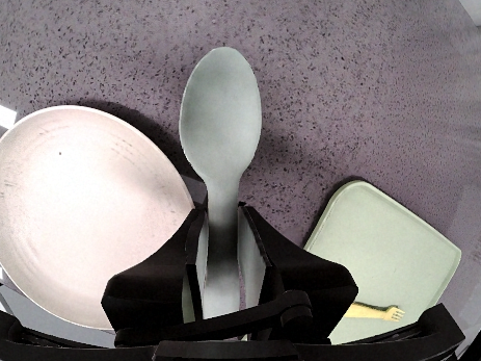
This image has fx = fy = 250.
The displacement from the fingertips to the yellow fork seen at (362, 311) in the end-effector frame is 18 centimetres right, 18 centimetres down and 5 centimetres forward.
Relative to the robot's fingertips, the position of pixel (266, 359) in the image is lower.
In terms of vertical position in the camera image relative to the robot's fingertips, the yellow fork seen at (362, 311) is further down.
